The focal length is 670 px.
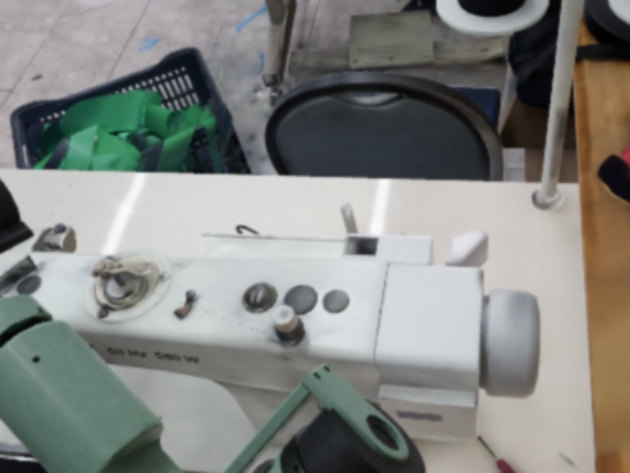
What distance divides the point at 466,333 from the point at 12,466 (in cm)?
53.9

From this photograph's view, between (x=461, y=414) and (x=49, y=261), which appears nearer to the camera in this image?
(x=461, y=414)

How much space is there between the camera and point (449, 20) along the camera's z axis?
1.897ft

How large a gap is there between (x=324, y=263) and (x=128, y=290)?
0.166 meters

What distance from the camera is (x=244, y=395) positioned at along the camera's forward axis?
62.9 cm

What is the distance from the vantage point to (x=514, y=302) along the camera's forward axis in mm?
528

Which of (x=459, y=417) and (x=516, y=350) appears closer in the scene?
(x=516, y=350)

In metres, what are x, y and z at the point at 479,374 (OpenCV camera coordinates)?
(0.132, 0.111, 0.529)

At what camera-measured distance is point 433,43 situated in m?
2.217

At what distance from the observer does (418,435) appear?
0.679m

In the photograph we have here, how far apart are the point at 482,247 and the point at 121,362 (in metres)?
0.342

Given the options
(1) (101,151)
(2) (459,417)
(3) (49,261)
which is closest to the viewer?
(2) (459,417)

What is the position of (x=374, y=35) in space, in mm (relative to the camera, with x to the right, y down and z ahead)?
(199, -667, 2227)

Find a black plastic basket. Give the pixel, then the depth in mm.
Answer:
(186, 58), 2045 mm

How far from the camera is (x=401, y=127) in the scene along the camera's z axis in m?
1.013

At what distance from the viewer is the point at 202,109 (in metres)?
1.924

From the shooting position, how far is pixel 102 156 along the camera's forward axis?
1794 mm

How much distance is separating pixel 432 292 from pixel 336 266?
0.087 metres
